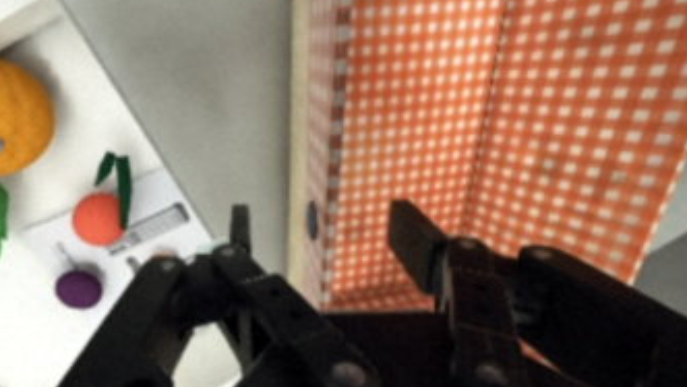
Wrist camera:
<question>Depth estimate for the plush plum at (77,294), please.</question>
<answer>about 0.325 meters</answer>
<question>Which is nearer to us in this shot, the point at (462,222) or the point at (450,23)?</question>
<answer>the point at (450,23)</answer>
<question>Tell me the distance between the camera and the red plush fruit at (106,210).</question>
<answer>about 0.308 meters</answer>
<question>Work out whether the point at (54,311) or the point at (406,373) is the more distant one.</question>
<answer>the point at (54,311)</answer>
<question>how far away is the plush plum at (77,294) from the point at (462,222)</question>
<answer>about 0.350 meters</answer>
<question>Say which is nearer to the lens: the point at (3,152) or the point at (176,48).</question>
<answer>the point at (176,48)</answer>
